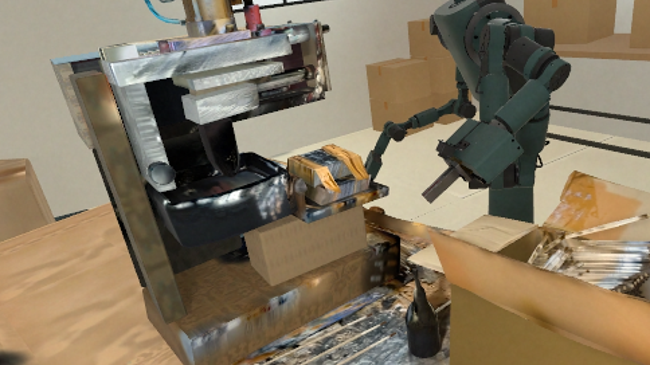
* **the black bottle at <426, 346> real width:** 4.8 cm
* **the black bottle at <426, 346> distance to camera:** 72.8 cm
